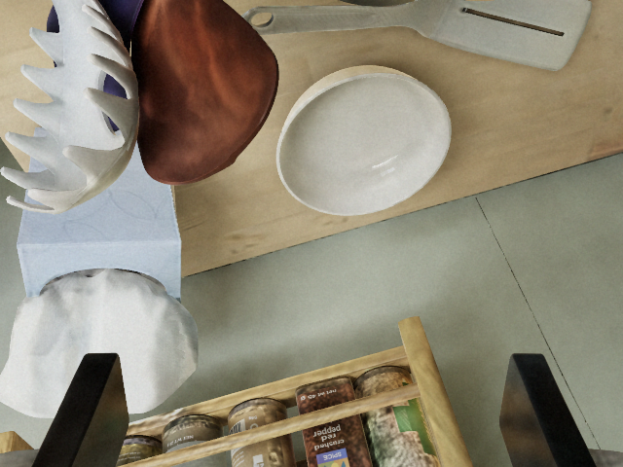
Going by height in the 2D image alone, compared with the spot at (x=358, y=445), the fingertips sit higher.
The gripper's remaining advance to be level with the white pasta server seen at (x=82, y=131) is 12 centimetres.
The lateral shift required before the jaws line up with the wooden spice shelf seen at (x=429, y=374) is 8 centimetres to the right.
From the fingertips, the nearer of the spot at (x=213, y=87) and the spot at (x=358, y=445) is the spot at (x=213, y=87).
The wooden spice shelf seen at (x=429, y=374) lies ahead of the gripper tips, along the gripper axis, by 23 centimetres.
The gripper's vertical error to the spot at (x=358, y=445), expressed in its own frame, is 25 centimetres down.
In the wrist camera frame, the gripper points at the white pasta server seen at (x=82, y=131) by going up.
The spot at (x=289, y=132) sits 42 centimetres from the gripper's fingertips.
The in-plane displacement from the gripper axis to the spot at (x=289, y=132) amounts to 2 centimetres to the left and 9 centimetres down.
